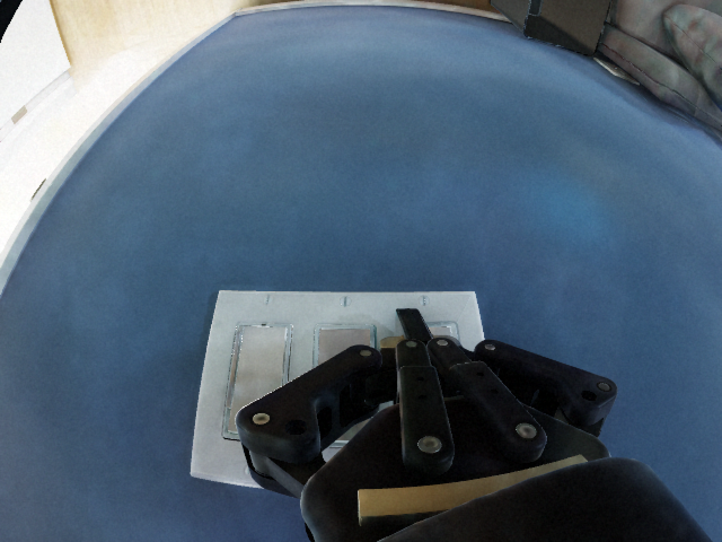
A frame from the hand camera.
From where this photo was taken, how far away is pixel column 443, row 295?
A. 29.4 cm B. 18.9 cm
B. 18.9 cm
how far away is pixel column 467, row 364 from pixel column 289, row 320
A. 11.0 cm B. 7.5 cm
A. 11.0 cm
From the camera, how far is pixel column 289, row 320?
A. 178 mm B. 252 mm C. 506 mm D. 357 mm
A. 178 mm
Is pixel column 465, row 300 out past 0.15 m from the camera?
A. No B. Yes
B. Yes
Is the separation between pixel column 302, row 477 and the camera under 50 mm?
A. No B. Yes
A. No
